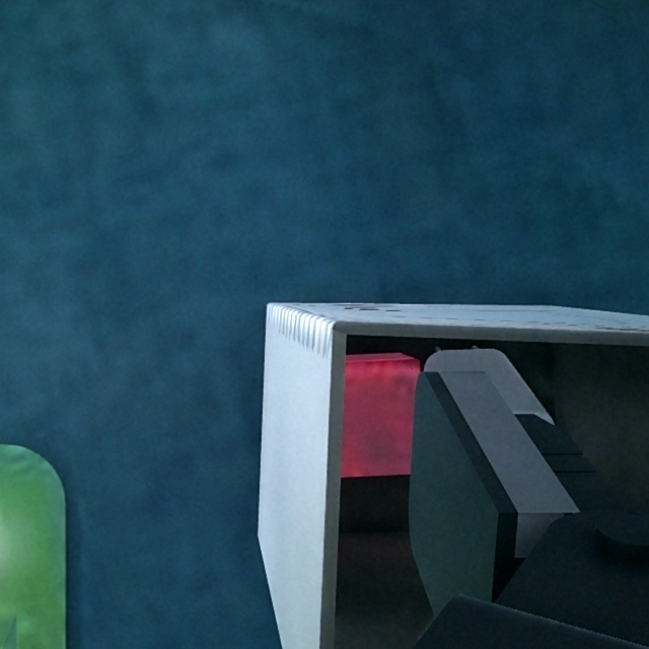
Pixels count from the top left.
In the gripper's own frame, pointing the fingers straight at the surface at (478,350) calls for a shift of 3.9 inches to the right and 2.7 inches down.
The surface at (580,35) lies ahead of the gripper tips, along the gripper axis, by 11.4 inches.
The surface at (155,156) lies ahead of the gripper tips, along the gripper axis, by 10.8 inches.
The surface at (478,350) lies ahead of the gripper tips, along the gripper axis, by 9.2 inches.
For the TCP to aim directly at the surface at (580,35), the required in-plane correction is 5.5 inches to the right and 1.2 inches up.
